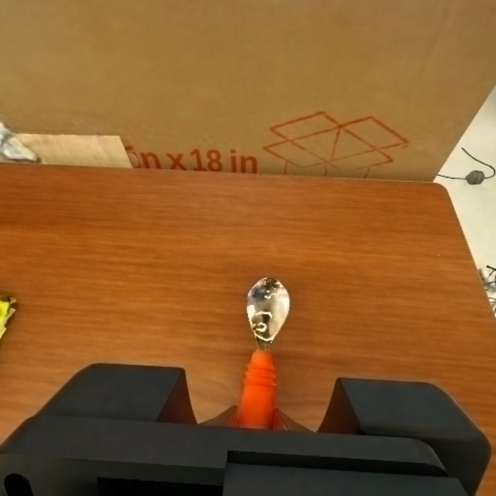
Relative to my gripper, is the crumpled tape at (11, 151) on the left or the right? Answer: left
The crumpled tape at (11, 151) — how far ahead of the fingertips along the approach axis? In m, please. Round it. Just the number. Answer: 0.20
